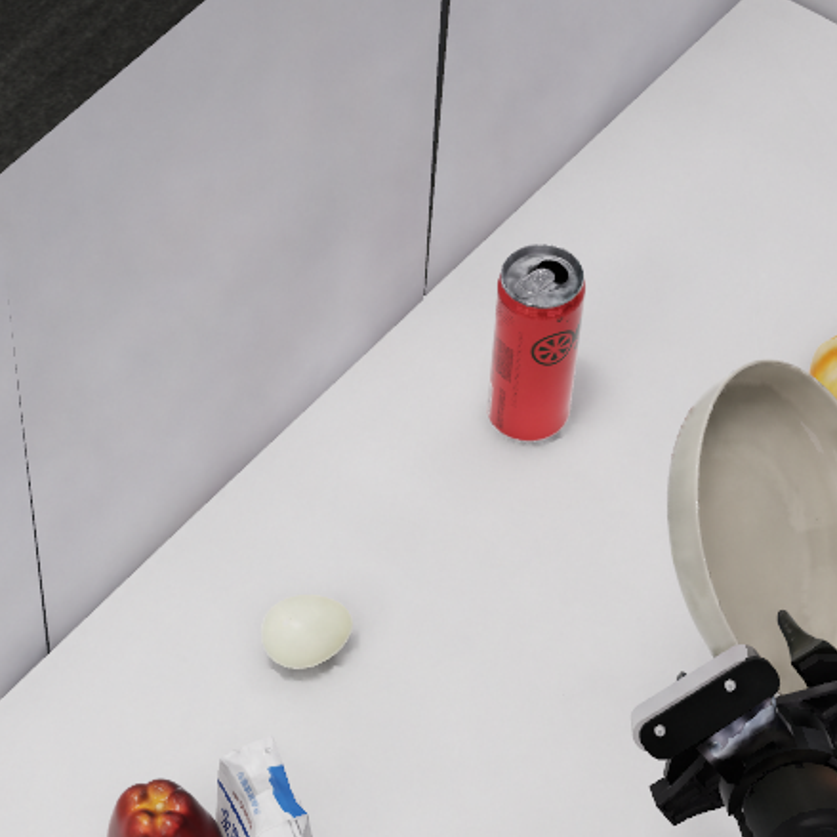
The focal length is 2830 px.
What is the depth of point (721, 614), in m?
1.581
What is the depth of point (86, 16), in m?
3.268
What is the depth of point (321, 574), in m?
1.917
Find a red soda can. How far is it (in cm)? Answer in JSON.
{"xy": [517, 361], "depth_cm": 188.5}
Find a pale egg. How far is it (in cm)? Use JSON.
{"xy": [319, 628], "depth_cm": 184.3}
